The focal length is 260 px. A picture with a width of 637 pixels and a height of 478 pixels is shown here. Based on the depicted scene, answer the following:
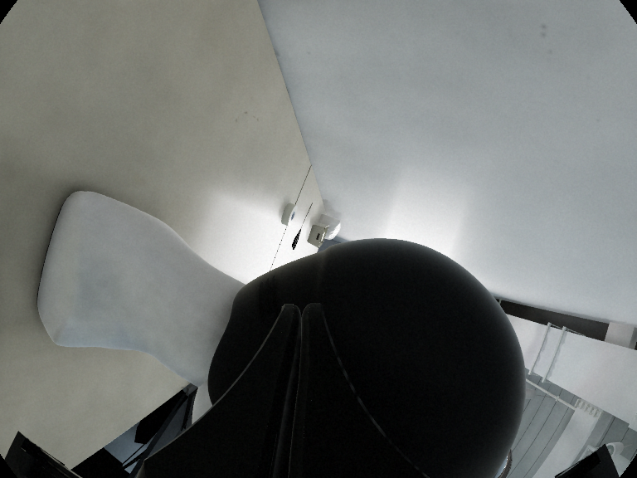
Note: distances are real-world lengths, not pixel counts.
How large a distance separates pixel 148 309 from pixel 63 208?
4.41 inches

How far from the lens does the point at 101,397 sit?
0.220m

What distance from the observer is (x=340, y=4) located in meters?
0.231

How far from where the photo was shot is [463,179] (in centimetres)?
56.4

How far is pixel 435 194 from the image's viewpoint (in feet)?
2.426

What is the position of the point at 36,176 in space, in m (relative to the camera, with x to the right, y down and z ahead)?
(-0.203, -0.045, 0.109)

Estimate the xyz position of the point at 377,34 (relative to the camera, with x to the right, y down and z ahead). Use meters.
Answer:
(0.076, -0.262, 0.263)

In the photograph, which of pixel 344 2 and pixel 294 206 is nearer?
pixel 344 2

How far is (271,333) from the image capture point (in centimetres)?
7.1

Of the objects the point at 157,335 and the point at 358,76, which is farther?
the point at 358,76

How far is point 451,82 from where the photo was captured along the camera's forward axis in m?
0.293

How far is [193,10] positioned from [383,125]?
1.344ft

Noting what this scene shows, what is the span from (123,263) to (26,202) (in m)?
0.096

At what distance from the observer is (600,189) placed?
0.924 feet

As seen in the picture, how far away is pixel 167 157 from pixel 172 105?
2.30 inches

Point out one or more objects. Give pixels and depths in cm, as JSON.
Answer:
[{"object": "basket", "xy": [315, 232], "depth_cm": 147.6}]

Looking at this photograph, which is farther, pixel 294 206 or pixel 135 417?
pixel 294 206

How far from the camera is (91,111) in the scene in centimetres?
13.7
